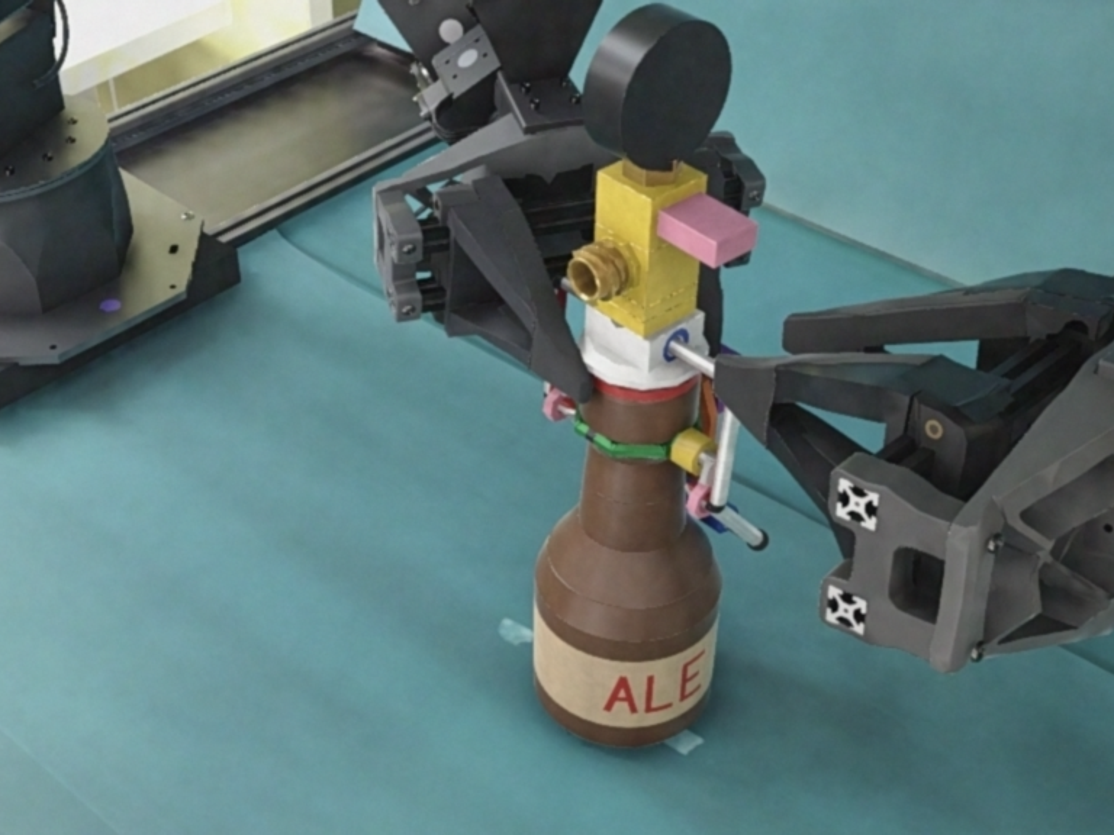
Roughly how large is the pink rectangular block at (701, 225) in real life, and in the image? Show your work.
Actual size ≈ 3.0 cm
Opposite edges: (667, 206), (746, 252)
Apparent size = √((746 − 667)² + (252 − 206)²) = 91 px
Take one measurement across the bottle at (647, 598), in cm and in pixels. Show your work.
Actual size ≈ 7.3 cm
Opposite edges: (535, 586), (719, 607)
Apparent size = √((719 − 535)² + (607 − 586)²) = 185 px
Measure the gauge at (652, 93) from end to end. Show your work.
Actual size ≈ 4.9 cm
Opposite edges: (620, 157), (692, 14)
Apparent size = √((692 − 620)² + (157 − 14)²) = 160 px
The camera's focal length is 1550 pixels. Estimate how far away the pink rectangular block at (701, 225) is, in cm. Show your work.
Distance from the camera = focal length × actual size / apparent size = 1550 × 3.0 / 91 = 51.1 cm
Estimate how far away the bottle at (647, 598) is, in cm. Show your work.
Distance from the camera = focal length × actual size / apparent size = 1550 × 7.3 / 185 = 61.2 cm
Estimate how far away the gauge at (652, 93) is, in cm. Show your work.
Distance from the camera = focal length × actual size / apparent size = 1550 × 4.9 / 160 = 47.5 cm
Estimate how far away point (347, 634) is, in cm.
69.8
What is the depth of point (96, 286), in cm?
86.3
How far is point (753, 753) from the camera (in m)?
0.639
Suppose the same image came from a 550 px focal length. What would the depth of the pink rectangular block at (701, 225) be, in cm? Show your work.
Distance from the camera = focal length × actual size / apparent size = 550 × 3.0 / 91 = 18.1 cm
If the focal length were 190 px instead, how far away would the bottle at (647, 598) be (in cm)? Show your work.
Distance from the camera = focal length × actual size / apparent size = 190 × 7.3 / 185 = 7.5 cm
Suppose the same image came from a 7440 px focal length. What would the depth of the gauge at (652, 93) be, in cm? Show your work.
Distance from the camera = focal length × actual size / apparent size = 7440 × 4.9 / 160 = 227.8 cm
